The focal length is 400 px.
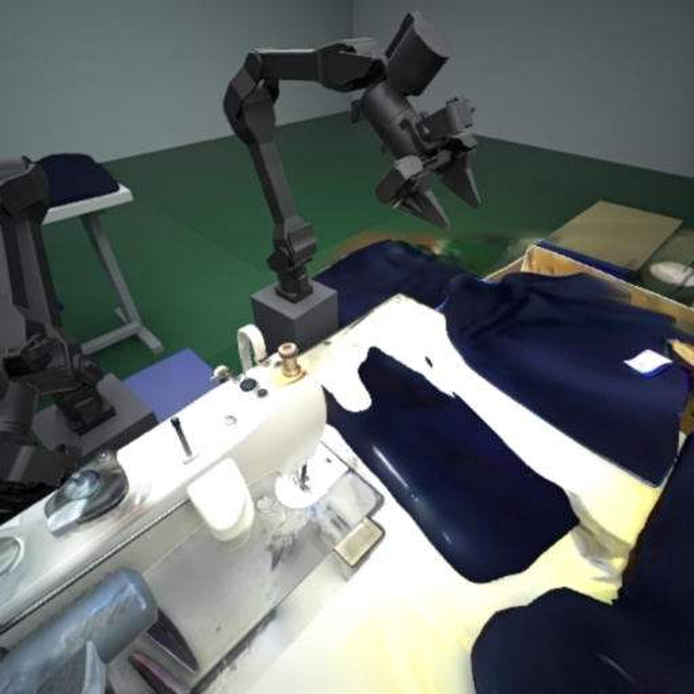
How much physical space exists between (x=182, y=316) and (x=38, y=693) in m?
1.94

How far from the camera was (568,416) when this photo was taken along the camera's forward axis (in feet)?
2.06

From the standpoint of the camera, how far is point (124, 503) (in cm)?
30.5

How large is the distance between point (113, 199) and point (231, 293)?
0.85 metres

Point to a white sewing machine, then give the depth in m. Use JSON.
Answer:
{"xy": [251, 513], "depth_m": 0.335}

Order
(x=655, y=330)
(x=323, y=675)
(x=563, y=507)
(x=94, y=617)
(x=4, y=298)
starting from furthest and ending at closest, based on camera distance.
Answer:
(x=655, y=330), (x=563, y=507), (x=4, y=298), (x=323, y=675), (x=94, y=617)

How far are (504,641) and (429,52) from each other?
0.63m

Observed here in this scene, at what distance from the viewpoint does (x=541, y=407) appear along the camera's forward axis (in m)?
0.65

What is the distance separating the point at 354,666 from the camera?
40.2 cm

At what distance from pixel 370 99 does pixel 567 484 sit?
1.906 feet

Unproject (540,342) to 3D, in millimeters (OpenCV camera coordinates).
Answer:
(361, -9, 753)

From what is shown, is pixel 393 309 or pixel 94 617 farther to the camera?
pixel 393 309

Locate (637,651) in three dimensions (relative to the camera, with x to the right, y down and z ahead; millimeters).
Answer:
(258, 270, 357)

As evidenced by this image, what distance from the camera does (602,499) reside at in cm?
53.6

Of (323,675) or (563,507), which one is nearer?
(323,675)

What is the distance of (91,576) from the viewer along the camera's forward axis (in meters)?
0.29

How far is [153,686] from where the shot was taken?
1.251 feet

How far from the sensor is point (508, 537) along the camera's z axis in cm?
48.9

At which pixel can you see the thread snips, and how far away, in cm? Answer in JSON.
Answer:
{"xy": [145, 671], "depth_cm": 39.0}
